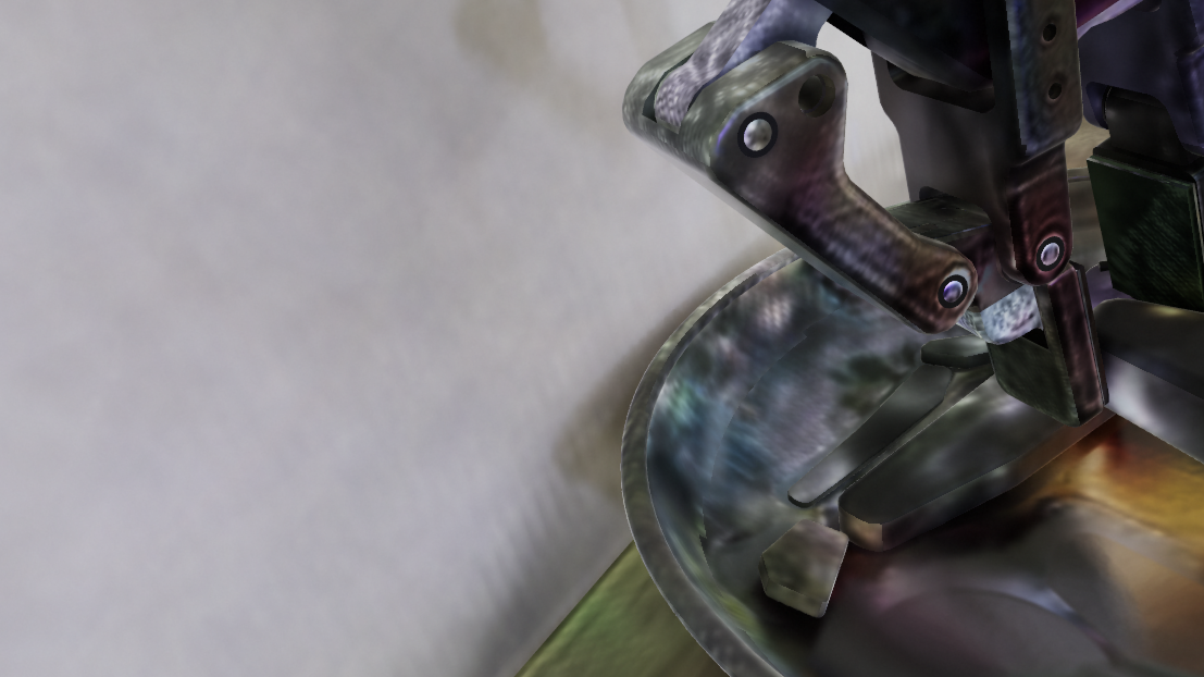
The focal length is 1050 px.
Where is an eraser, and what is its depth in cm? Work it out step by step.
Pixel: (793, 568)
Opposite edges: (763, 552), (836, 577)
Apparent size = √((836 − 763)² + (577 − 552)²) = 77 px
True size ≈ 1.8 cm
Distance from the camera = focal length × true size / apparent size = 1050 × 1.8 / 77 = 24.5 cm
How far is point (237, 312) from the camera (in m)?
0.208
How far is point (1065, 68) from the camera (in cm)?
14.9
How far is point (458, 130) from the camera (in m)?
0.253
